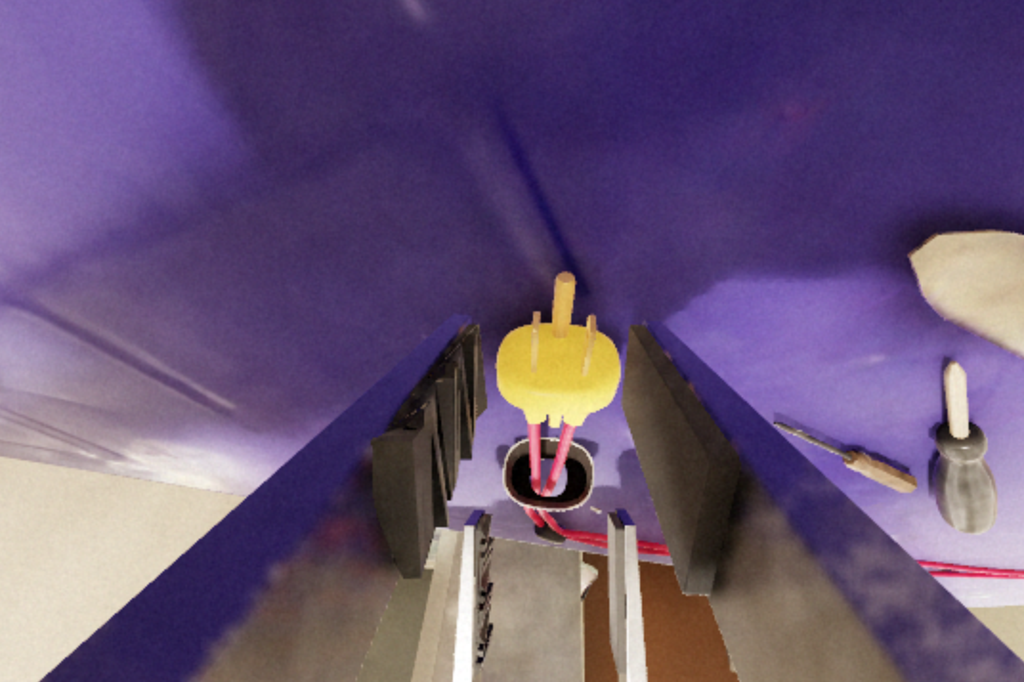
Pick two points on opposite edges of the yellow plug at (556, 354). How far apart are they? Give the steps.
Real size ≈ 3.0 cm
Opposite edges: (526, 325), (606, 404)
Apparent size = √((606 - 526)² + (404 - 325)²) = 112 px
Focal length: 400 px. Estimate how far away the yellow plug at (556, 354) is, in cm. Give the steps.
Depth = focal length × real size / apparent size = 400 × 3.0 / 112 = 10.7 cm
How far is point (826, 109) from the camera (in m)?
0.07
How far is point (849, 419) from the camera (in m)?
0.15
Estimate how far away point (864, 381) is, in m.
0.13
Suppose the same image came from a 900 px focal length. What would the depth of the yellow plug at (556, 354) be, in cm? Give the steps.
Depth = focal length × real size / apparent size = 900 × 3.0 / 112 = 24.1 cm
